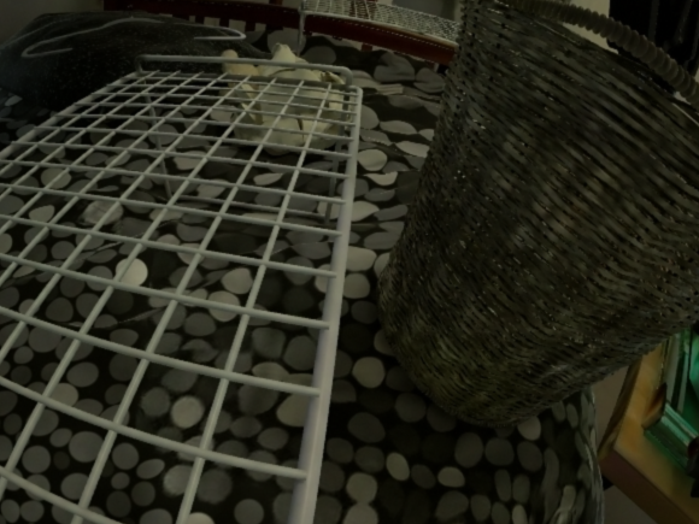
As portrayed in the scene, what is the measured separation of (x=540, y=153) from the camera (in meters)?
0.164

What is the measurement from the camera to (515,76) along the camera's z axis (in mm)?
159

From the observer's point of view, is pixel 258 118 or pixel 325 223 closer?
pixel 325 223

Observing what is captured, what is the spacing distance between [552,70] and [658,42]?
104 mm

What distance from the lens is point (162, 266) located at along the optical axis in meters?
0.343

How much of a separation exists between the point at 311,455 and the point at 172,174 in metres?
0.515

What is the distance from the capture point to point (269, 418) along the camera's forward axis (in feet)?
0.860

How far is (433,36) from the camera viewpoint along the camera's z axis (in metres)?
0.700

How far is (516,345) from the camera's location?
0.218 metres

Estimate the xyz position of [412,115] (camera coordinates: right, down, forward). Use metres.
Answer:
(0.143, -0.322, 0.835)

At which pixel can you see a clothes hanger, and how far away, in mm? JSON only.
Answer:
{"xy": [27, 56], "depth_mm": 459}

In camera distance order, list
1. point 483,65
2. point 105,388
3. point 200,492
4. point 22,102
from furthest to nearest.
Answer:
point 22,102 > point 105,388 > point 200,492 > point 483,65

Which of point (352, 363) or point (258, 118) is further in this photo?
point (258, 118)

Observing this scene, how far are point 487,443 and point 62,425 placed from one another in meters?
0.315

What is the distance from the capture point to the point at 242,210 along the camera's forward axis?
49.9cm

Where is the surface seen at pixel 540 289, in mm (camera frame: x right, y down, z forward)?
(100, 15, 193)

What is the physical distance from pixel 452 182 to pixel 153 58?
1.077ft

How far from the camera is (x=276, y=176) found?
54.0 cm

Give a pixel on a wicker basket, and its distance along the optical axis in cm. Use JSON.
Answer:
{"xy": [497, 5], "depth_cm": 15.2}
